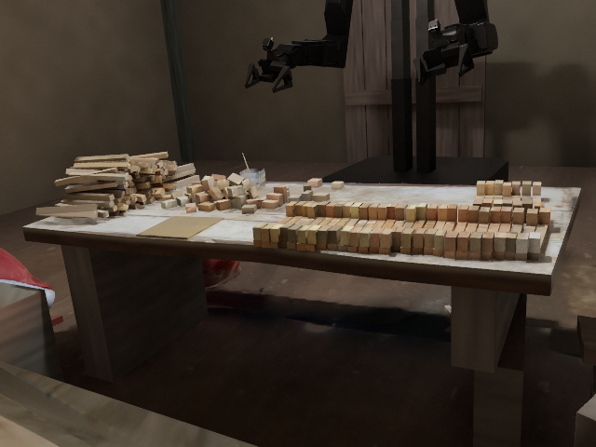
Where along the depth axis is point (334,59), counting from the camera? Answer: 1.99 meters
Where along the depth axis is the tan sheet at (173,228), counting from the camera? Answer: 1.11 meters
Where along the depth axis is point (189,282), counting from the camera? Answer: 1.55 meters
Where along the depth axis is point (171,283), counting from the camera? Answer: 1.48 meters
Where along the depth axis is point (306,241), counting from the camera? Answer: 0.93 meters
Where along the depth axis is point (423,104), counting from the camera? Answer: 2.05 meters
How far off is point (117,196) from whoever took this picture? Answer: 1.26 meters
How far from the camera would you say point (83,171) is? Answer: 1.28 meters
